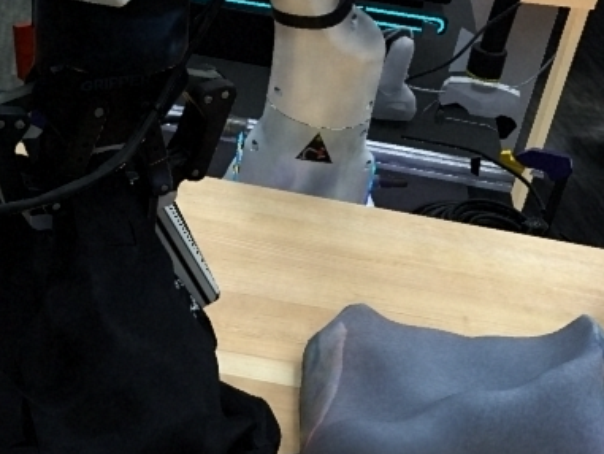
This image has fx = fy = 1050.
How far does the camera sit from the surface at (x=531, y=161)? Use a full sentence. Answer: In camera coordinates, the surface at (x=531, y=161) has a depth of 1316 millimetres.
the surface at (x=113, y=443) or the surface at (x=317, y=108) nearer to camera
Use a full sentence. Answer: In the depth comparison of the surface at (x=113, y=443) and the surface at (x=317, y=108), the closer one is the surface at (x=113, y=443).
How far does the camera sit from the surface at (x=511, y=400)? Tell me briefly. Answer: The depth of the surface at (x=511, y=400) is 671 millimetres.
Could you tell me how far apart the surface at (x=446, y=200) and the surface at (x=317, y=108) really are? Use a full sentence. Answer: From the surface at (x=446, y=200) to the surface at (x=317, y=108) it is 291 millimetres.
